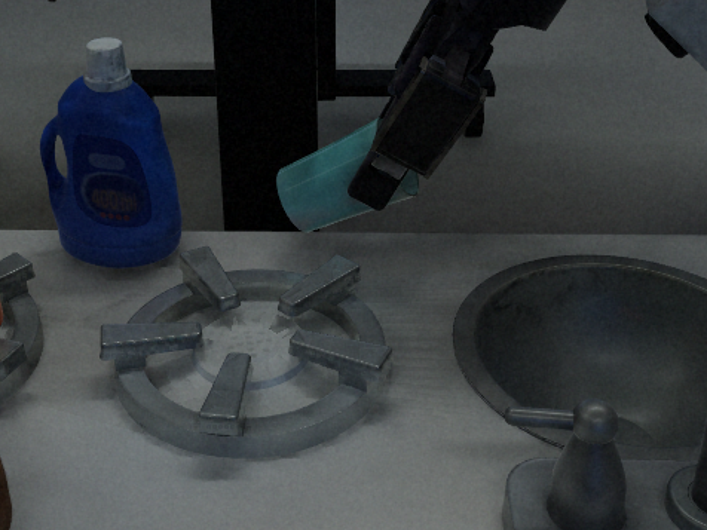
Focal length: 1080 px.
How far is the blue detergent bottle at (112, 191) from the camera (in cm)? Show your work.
True size ≈ 10.2 cm
Opposite edges: (92, 90), (128, 267)
Apparent size = √((128 − 92)² + (267 − 90)²) = 181 px
Depth = focal length × true size / apparent size = 1080 × 10.2 / 181 = 60.9 cm
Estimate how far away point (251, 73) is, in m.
0.847
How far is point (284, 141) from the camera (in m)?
0.870
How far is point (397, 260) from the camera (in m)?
0.606
